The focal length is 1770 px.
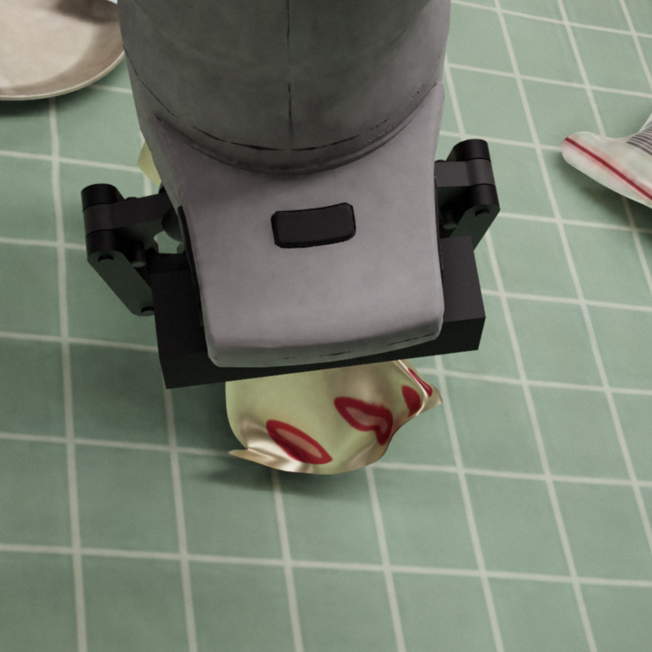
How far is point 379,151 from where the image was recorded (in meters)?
0.466

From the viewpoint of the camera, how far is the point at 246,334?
461 millimetres

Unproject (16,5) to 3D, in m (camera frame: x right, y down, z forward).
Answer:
(-0.135, -0.140, 0.774)

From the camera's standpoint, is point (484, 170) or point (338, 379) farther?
point (338, 379)

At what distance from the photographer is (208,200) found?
463mm

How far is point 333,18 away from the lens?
398 millimetres

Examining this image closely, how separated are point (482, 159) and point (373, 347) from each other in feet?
0.440

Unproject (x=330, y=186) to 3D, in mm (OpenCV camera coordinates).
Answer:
(1, -37, 464)

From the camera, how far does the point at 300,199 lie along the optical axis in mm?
463

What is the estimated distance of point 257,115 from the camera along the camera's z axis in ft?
1.451

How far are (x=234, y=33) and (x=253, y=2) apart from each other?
1.5 centimetres

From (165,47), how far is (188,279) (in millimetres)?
77

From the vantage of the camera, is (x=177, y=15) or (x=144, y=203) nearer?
(x=177, y=15)

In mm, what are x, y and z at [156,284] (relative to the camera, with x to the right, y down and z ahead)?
(-47, -11, 490)

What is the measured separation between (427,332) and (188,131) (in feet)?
0.268

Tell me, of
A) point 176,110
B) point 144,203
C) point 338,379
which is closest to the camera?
point 176,110

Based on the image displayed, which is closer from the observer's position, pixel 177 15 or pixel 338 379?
pixel 177 15

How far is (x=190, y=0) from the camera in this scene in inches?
15.63

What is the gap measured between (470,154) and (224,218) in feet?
0.470

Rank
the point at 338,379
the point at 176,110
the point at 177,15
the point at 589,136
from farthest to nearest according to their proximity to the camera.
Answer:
the point at 589,136, the point at 338,379, the point at 176,110, the point at 177,15

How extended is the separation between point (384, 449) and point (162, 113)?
0.211 metres

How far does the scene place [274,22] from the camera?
39.6 cm

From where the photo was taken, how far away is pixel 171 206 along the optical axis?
1.842 feet
